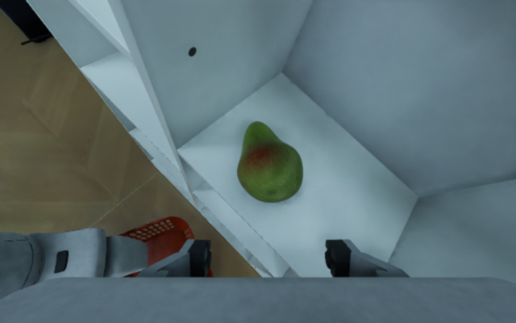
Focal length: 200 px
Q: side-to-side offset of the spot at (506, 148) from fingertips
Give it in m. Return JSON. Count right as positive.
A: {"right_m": 0.240}
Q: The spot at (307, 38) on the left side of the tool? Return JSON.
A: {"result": false}
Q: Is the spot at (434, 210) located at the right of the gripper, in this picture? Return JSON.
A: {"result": true}
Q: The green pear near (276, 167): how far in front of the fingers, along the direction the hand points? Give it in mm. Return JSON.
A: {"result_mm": 46}
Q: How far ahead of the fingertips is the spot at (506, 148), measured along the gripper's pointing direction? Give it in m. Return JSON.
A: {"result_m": 0.072}
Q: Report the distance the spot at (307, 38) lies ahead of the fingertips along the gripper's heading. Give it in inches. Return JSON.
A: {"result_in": 6.1}
